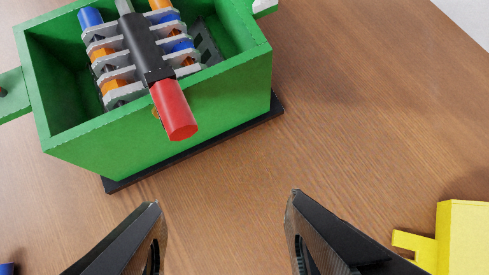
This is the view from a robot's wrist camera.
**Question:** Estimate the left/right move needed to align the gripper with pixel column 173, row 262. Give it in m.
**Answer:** 0.050 metres left.

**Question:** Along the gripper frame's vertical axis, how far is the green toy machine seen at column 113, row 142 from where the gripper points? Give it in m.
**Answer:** It's 0.045 metres down.

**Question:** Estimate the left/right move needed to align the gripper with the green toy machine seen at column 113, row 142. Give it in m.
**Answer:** 0.082 metres left.

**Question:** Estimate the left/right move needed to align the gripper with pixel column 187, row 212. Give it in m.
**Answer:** 0.037 metres left.

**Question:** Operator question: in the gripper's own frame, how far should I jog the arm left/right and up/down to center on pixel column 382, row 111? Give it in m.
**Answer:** Shift 0.168 metres right and 0.061 metres down.

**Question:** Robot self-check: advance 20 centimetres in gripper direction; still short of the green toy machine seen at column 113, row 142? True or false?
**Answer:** false

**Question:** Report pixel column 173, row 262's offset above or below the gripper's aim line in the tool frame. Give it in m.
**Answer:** Go 0.168 metres down.

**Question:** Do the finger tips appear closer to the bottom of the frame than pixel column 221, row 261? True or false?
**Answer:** False.

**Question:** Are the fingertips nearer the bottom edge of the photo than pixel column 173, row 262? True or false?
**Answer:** False.

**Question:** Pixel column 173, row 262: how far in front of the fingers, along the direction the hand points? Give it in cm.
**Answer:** 11.4 centimetres or so.

